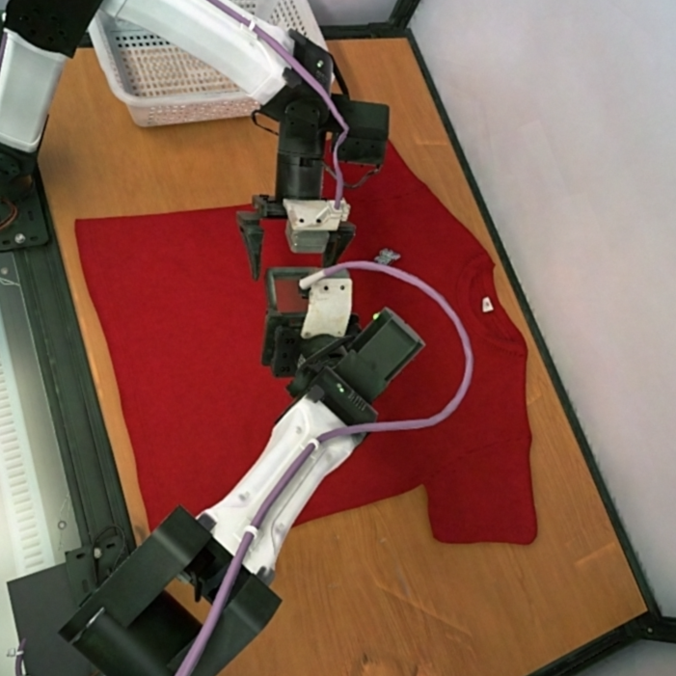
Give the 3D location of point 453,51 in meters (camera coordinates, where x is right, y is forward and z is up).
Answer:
(0.216, 1.181, 0.534)

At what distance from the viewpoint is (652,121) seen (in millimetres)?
844

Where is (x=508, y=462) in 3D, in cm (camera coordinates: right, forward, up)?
(26.8, 98.5, -19.6)

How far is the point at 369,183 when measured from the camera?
108.0 centimetres

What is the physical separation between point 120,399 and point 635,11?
85.1 cm

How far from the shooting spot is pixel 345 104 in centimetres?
71.6

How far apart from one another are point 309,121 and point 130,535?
543 millimetres

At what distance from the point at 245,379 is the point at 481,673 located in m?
0.526

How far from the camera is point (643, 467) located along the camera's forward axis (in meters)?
0.983

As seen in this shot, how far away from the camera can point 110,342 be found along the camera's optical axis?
854 mm

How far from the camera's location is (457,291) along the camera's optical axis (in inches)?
41.76

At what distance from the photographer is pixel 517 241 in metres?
1.135

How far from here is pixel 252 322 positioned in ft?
3.044

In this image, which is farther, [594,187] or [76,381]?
[594,187]

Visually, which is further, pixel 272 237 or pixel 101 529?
pixel 272 237

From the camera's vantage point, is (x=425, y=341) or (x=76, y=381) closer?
(x=76, y=381)

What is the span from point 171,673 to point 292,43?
22.54 inches
